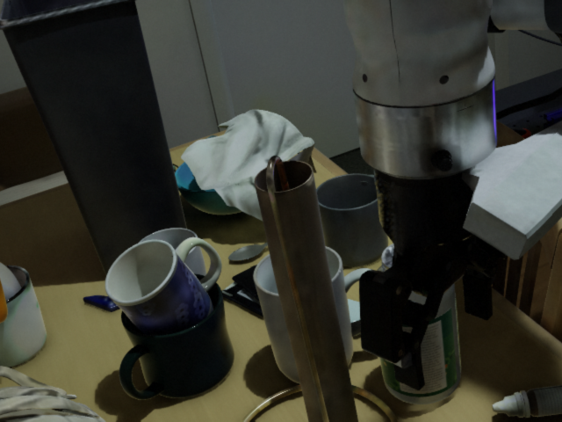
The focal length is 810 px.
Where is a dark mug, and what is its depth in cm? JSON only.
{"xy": [181, 365], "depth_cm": 81.9}
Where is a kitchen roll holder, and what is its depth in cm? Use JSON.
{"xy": [312, 364], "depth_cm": 68.2}
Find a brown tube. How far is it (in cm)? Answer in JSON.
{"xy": [314, 294], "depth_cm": 64.8}
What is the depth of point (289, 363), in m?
0.818
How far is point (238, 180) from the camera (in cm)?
105.8
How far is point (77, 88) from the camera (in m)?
0.913
